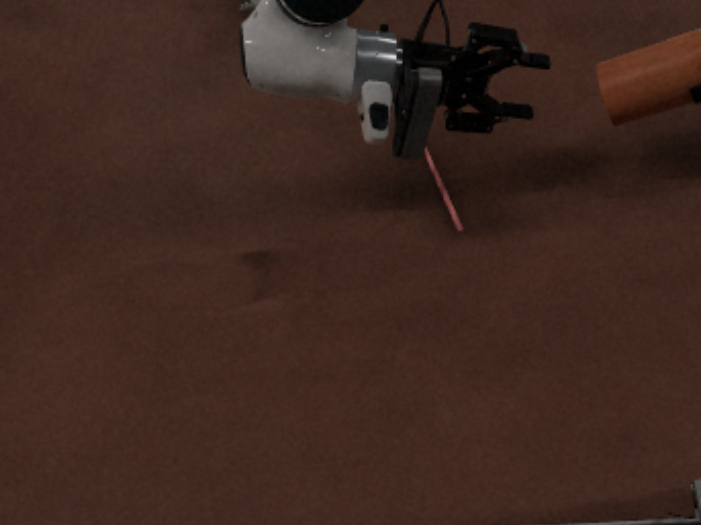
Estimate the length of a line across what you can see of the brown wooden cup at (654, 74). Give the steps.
Actual span ~ 7.9 cm
Edge pixels: (645, 47), (666, 110)
Apparent span = sqrt((666 - 645)**2 + (110 - 47)**2) = 66 px
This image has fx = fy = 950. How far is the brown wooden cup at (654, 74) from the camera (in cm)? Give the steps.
Depth = focal length * actual span / apparent span = 950 * 7.9 / 66 = 113.7 cm
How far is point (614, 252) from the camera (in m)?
1.187
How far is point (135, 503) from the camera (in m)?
1.065
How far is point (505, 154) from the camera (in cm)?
133.4
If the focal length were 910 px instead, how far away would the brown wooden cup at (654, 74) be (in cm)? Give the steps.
Depth = focal length * actual span / apparent span = 910 * 7.9 / 66 = 108.9 cm
